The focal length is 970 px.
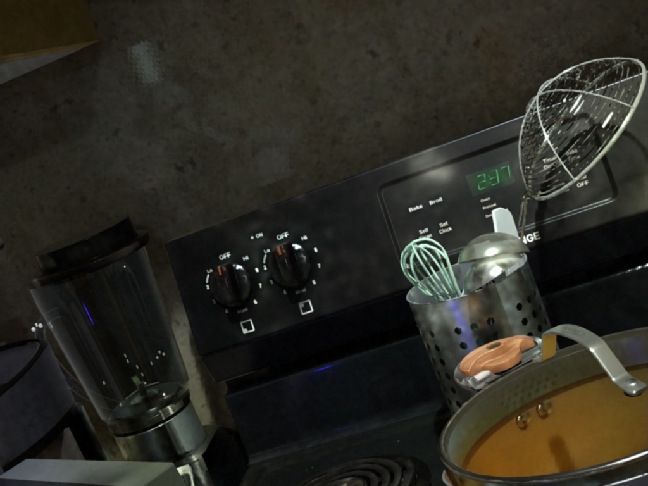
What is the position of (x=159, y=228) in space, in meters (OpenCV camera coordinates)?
(-0.211, -0.019, 1.245)

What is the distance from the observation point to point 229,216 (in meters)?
1.225

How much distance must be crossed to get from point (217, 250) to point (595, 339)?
56.6 cm

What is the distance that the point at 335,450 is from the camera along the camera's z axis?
3.678 feet

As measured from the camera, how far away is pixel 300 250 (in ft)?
3.564

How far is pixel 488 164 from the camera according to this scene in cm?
104.2

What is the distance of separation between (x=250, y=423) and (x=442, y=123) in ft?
1.389

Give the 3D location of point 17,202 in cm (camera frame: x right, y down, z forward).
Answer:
(-40.0, -5.3, 126.9)

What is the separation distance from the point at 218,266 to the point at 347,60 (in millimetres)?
288

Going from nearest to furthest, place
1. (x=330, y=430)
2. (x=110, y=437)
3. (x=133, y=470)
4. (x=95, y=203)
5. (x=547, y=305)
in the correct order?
(x=133, y=470) < (x=547, y=305) < (x=330, y=430) < (x=95, y=203) < (x=110, y=437)

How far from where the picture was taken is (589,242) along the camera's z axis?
40.16 inches

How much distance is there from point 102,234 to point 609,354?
0.646 meters

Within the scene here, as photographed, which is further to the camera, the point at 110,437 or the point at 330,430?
the point at 110,437

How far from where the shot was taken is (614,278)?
1.046m

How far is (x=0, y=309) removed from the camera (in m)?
1.314

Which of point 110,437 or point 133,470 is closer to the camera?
point 133,470

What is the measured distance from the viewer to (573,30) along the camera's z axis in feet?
3.607
